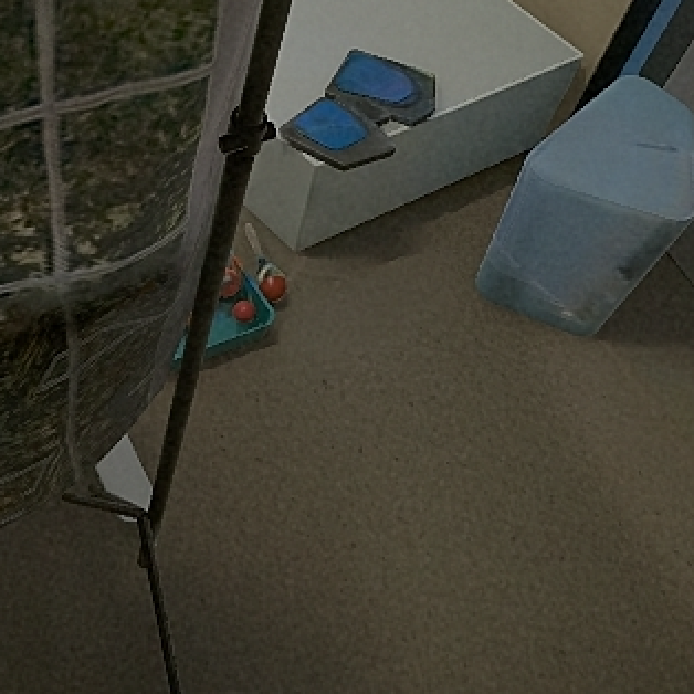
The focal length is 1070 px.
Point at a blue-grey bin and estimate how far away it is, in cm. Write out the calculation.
Position in the image: (586, 224)
Edges: (506, 308), (682, 104)
Span in the image = √((682 − 506)² + (308 − 104)²) = 269 px
True span ≈ 48.9 cm
Depth = focal length × true span ÷ span in the image = 1070 × 48.9 ÷ 269 = 194.5 cm
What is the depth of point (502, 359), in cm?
201.5
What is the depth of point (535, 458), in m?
1.907
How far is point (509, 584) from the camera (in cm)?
177.7
